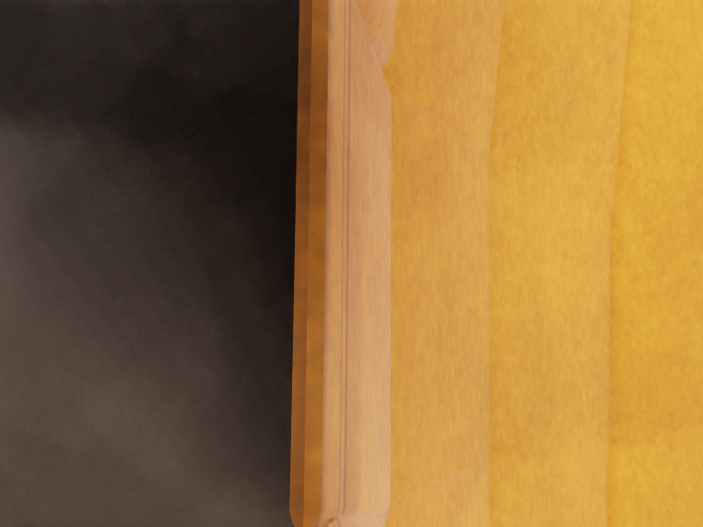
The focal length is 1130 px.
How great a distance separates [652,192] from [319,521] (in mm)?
253

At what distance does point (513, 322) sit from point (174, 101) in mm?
107

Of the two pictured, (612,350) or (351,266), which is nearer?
(351,266)

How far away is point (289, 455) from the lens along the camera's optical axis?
303 mm

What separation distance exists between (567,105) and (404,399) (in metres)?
0.14

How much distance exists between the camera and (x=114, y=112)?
0.924 ft

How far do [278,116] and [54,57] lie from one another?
6.1 centimetres

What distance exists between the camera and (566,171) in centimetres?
33.1

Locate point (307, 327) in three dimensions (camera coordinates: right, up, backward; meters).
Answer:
(-0.006, -0.008, -0.144)

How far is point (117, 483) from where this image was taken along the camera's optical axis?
0.28m

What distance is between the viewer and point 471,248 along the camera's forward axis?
0.904 feet

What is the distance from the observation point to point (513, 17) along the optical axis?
1.001 feet

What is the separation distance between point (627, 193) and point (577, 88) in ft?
0.15

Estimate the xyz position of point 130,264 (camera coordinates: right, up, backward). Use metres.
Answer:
(-0.055, 0.000, -0.282)

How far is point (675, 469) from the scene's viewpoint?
1.199 feet

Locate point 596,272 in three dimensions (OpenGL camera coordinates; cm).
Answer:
(7.6, -0.3, -34.7)

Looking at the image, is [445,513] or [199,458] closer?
[445,513]

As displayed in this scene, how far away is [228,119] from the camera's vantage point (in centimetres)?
29.7

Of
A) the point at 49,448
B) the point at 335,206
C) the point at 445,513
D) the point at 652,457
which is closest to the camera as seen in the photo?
the point at 335,206

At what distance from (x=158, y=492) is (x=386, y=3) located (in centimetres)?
14.1

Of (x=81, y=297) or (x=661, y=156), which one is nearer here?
(x=81, y=297)

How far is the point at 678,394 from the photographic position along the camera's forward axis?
14.52 inches

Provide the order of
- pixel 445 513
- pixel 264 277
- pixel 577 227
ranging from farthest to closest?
pixel 577 227 > pixel 264 277 > pixel 445 513
